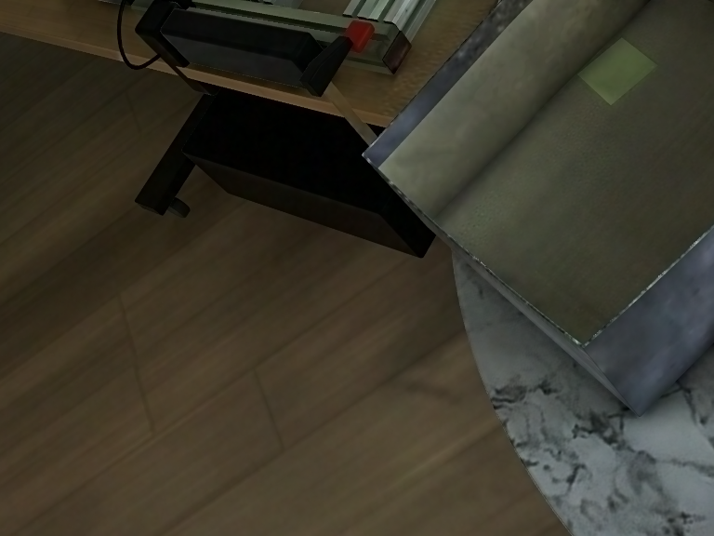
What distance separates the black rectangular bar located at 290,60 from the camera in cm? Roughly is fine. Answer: 108 cm
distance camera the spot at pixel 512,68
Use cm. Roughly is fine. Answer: 88 cm
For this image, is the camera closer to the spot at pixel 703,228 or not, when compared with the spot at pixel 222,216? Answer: yes
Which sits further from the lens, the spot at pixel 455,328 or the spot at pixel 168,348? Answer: the spot at pixel 168,348
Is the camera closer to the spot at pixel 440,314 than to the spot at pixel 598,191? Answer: no
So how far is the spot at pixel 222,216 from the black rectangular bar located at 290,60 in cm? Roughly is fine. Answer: 114 cm
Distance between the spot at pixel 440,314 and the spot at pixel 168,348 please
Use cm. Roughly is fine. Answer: 59 cm
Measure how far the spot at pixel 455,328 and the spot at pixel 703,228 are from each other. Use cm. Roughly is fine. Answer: 100 cm
